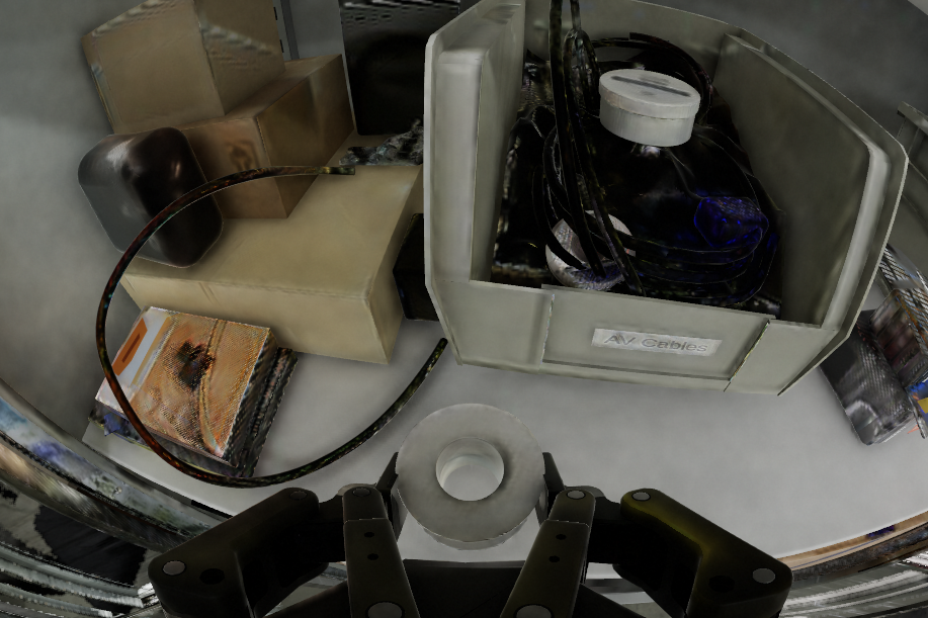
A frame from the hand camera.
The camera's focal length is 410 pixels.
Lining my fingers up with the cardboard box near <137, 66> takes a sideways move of 0.215m to the left.
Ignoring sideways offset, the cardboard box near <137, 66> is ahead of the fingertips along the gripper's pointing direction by 0.010m.
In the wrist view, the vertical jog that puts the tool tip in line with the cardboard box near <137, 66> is 0.219m up.
